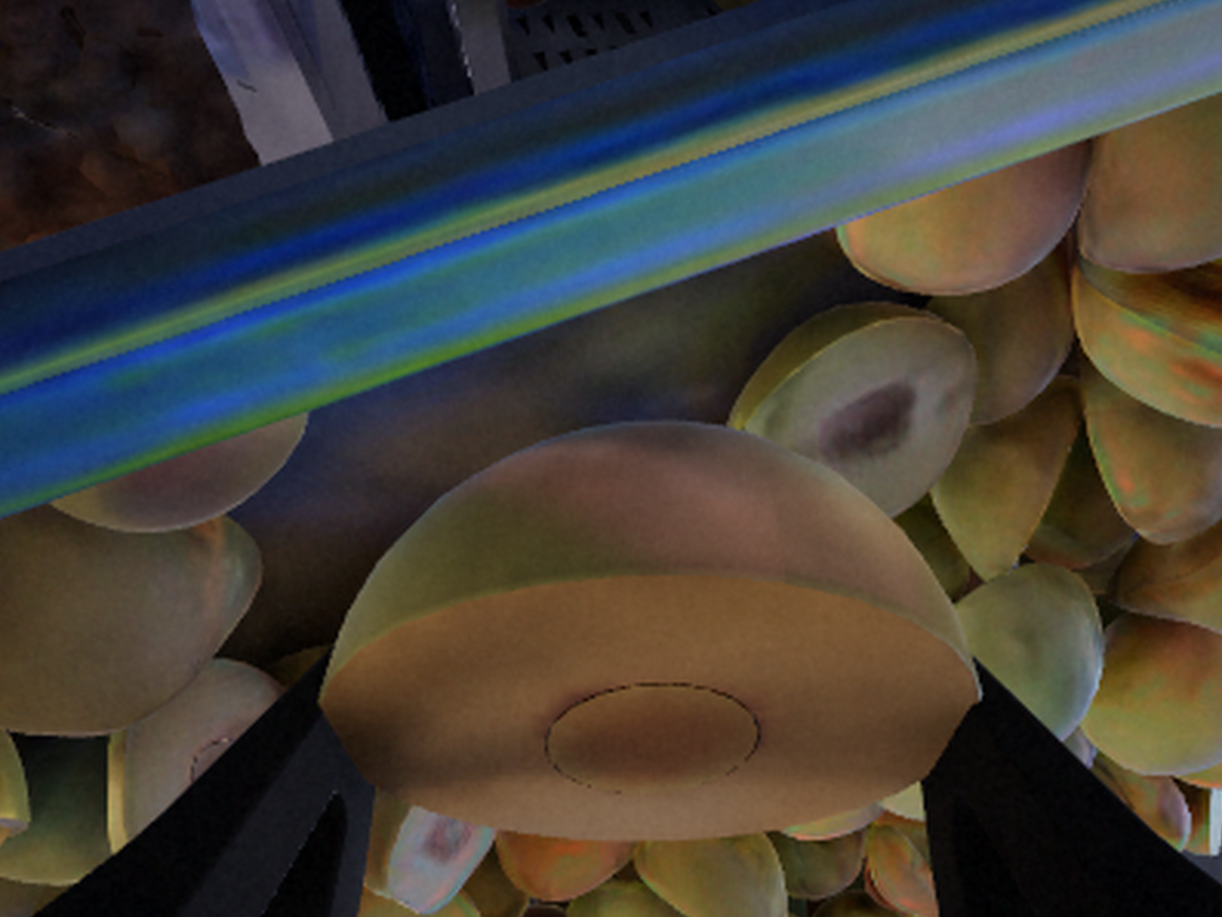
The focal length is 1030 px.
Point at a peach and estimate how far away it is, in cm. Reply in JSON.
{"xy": [838, 681], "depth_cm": 9.0}
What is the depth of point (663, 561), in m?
0.076
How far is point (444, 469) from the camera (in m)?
0.236
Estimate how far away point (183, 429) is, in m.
0.128
